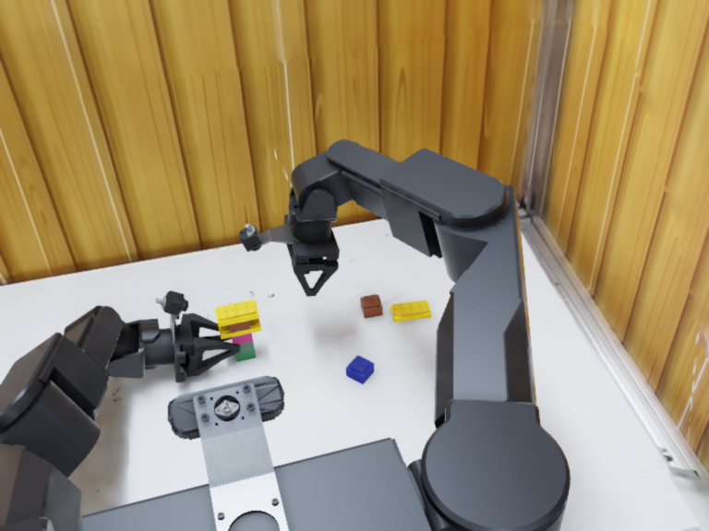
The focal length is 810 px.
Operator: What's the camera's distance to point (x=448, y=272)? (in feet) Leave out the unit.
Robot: 3.2
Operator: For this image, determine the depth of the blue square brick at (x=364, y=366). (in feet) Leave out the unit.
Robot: 4.1
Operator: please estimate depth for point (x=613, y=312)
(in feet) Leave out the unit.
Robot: 4.5
